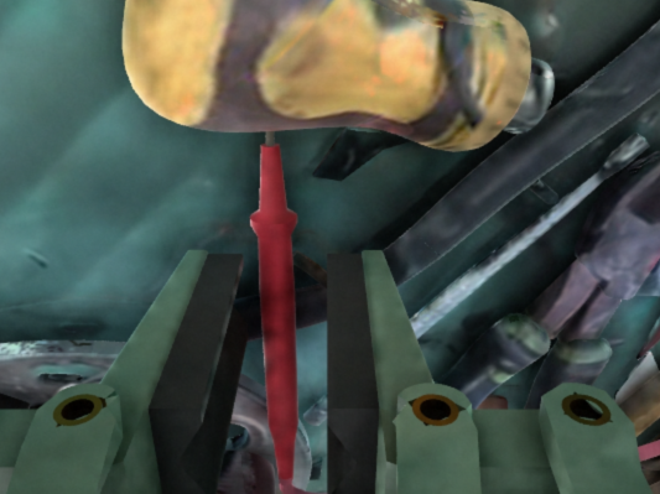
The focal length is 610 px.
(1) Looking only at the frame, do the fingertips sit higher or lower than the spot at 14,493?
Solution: The fingertips are higher in the frame.
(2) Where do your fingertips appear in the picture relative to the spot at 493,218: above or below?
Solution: The fingertips appear below the spot at 493,218 in the picture.
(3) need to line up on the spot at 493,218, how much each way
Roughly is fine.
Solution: The move is 0.05 m right and 0.01 m up.
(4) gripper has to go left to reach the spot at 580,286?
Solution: No
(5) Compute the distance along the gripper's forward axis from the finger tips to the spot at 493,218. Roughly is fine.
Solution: Something like 0.02 m.
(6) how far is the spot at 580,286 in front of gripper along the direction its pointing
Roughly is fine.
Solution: 0.02 m along the approach axis.
